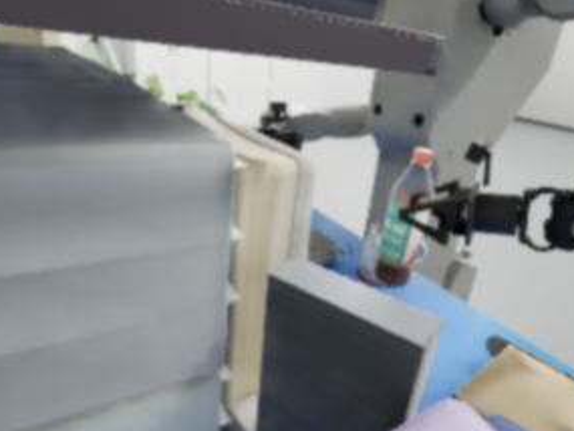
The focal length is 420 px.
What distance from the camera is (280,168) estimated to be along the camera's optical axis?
1.165 ft

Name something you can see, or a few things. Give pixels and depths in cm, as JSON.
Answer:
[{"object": "clear plastic bottle", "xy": [397, 238], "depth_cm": 64.2}]

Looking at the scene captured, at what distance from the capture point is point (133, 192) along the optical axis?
0.779 ft

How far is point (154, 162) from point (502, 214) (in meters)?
0.489

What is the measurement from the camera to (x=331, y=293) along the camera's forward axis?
29.7 cm

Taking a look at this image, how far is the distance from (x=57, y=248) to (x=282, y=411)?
227mm

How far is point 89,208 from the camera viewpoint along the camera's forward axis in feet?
0.749

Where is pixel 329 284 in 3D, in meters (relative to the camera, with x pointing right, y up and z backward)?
(0.031, -0.051, -0.306)

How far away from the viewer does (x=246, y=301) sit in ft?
1.262

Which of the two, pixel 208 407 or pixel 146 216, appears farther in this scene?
pixel 208 407

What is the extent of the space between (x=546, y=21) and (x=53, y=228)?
1.057 meters

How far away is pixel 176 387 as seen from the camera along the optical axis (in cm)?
31.6

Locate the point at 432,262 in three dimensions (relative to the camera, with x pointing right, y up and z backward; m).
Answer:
(0.358, -0.118, -1.036)

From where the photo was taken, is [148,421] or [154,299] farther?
[148,421]

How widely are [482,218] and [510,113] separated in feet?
1.718

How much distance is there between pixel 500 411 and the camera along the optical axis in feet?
1.650

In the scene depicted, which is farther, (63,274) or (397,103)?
(397,103)

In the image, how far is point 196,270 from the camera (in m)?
0.282
